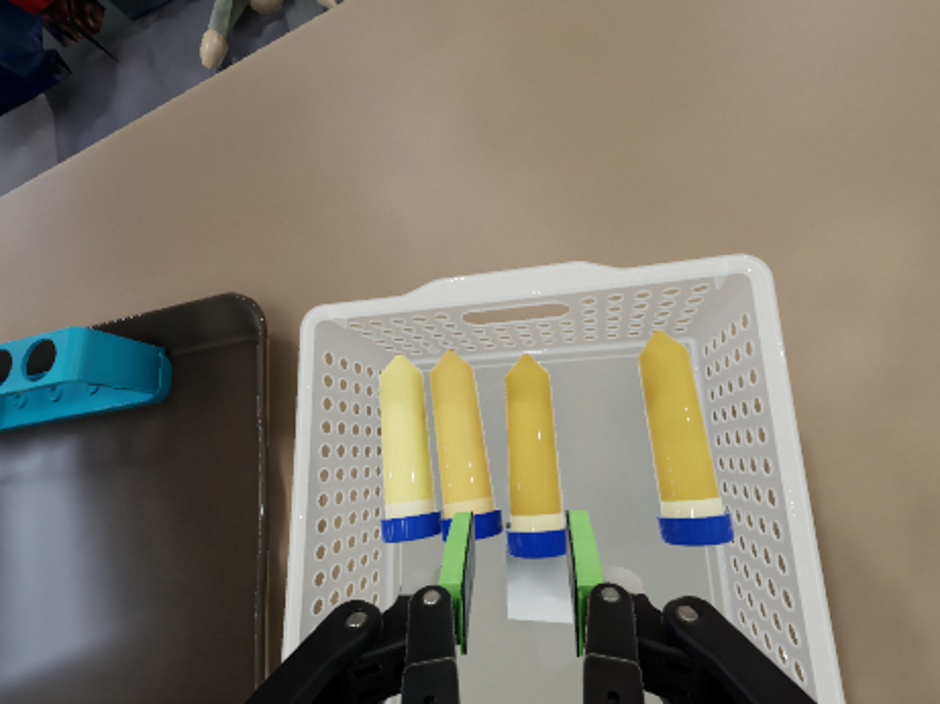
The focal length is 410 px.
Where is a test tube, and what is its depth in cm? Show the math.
Pixel: (525, 403)
Edge pixels: (524, 353), (537, 530)
Span in the image = sqrt((537 - 524)^2 + (530 - 353)^2) = 177 px
True span: about 9.6 cm
Distance from the camera = focal length * true span / span in the image = 410 * 9.6 / 177 = 22.2 cm
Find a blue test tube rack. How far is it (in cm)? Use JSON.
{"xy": [90, 366], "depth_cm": 26.4}
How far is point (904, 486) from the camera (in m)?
0.202
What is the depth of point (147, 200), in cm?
35.8
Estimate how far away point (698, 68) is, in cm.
26.9
